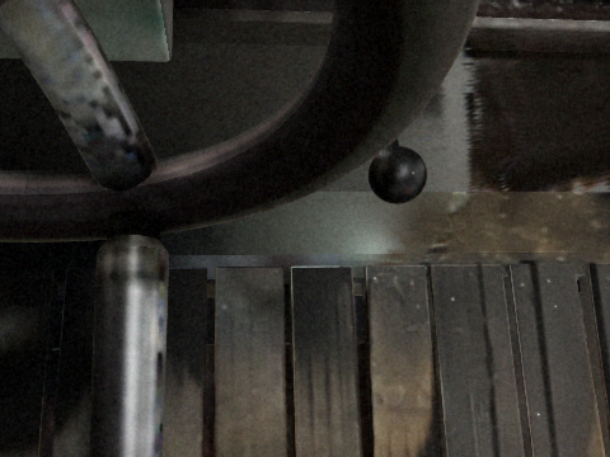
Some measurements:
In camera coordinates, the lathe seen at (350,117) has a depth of 0.117m.
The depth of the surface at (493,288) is 0.780m.
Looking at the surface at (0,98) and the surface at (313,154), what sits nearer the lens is the surface at (313,154).
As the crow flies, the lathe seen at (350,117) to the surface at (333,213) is 0.695m.
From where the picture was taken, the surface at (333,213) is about 0.812m away.
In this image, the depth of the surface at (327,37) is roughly 0.468m.
